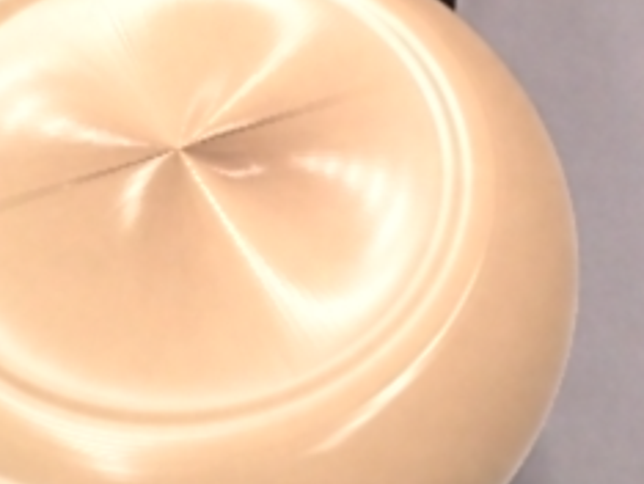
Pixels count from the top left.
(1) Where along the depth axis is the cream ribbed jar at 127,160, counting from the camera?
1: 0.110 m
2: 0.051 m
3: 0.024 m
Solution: 1: 0.110 m
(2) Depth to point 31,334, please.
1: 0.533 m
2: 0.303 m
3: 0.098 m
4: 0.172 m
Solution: 3: 0.098 m
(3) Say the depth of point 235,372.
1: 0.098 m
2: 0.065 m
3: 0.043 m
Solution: 1: 0.098 m
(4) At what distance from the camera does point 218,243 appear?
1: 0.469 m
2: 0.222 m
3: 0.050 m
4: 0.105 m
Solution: 4: 0.105 m
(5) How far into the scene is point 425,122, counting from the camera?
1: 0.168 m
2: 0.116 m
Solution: 2: 0.116 m
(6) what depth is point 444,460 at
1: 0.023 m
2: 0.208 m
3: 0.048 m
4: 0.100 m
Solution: 4: 0.100 m
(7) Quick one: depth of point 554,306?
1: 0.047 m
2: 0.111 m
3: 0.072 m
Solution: 2: 0.111 m
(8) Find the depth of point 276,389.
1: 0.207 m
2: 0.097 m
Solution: 2: 0.097 m
